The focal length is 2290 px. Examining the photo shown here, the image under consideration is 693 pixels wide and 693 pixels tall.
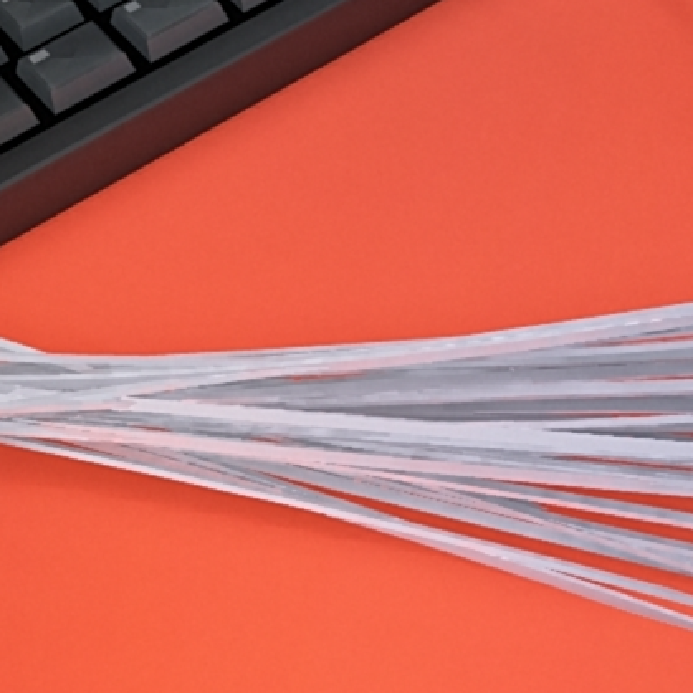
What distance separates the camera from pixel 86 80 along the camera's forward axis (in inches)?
18.09

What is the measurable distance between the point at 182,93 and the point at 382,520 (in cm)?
10.8

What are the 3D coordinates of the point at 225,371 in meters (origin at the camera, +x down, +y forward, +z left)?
(0.004, 0.401, 0.021)

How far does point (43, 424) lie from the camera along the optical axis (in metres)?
0.410

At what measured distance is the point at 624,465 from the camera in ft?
1.342

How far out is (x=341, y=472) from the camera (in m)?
0.406

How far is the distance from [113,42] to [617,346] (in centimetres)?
13.4

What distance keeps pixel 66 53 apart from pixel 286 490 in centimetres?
11.0

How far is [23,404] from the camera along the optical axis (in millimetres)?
407

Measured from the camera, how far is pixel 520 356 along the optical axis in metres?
0.394

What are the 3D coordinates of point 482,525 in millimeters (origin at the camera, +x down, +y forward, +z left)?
(31, 403, -24)

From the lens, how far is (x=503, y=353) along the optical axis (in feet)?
1.286

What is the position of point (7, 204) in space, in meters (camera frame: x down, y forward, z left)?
(-0.028, 0.451, 0.067)

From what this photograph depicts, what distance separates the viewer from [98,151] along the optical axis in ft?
1.503

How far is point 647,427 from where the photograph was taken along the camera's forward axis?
0.405 metres
